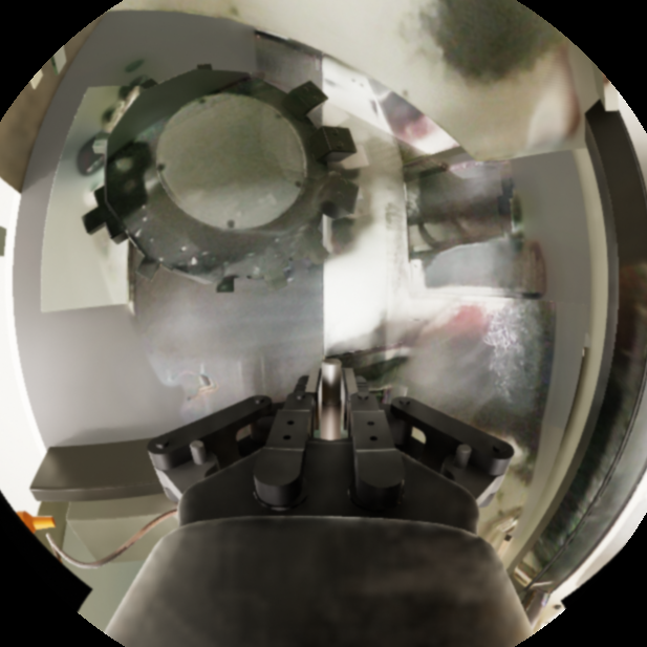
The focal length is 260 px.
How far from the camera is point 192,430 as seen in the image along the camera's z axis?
83 millimetres

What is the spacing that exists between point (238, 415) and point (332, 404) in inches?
2.45

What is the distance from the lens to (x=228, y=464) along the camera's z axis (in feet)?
0.293

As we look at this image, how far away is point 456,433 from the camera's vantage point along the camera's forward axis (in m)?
0.080

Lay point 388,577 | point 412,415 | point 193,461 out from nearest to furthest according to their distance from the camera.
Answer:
1. point 388,577
2. point 193,461
3. point 412,415

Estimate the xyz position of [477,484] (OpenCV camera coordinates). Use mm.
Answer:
(49, 51, 61)

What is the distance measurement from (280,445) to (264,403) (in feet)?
0.127

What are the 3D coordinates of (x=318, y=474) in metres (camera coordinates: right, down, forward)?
(-0.001, 0.044, 0.067)

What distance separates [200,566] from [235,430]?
0.077m

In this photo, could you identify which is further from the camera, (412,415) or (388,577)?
(412,415)

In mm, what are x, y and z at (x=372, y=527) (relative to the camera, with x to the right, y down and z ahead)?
(6, 25, 25)

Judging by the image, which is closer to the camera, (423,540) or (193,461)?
(423,540)

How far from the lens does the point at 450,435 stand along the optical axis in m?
0.080

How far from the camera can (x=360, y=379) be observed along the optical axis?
148mm

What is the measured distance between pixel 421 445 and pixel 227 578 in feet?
0.349

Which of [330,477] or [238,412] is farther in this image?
[238,412]

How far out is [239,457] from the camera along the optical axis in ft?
0.310

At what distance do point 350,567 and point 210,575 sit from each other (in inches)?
0.62

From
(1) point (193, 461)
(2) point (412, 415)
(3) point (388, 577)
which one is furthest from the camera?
(2) point (412, 415)

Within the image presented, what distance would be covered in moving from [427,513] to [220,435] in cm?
7.4

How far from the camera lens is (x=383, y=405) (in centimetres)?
11.6

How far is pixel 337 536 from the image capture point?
2.3cm

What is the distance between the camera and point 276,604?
0.014 meters
